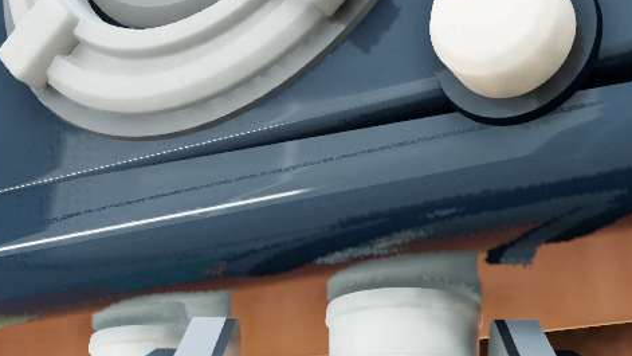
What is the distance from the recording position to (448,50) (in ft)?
0.416

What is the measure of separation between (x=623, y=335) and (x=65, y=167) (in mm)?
100

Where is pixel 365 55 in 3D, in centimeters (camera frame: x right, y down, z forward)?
(0.7, -1.8, 14.7)

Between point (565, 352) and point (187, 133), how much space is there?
67 mm

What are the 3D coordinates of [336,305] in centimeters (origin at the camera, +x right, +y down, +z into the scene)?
(0.3, 2.0, 15.6)

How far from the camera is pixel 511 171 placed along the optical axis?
0.424 ft

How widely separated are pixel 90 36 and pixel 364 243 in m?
0.063

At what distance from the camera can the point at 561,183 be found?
126mm

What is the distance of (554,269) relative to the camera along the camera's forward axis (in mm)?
143

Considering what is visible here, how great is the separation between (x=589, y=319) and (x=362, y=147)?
5.5 centimetres

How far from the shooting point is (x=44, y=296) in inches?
6.78

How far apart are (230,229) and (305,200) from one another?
14mm

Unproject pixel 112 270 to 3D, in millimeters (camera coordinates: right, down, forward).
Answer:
(-32, 15, 163)

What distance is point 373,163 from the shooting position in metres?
0.140

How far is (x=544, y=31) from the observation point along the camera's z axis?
0.401 ft

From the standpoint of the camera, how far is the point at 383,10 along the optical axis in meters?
0.149

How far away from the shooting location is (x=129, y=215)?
0.531ft
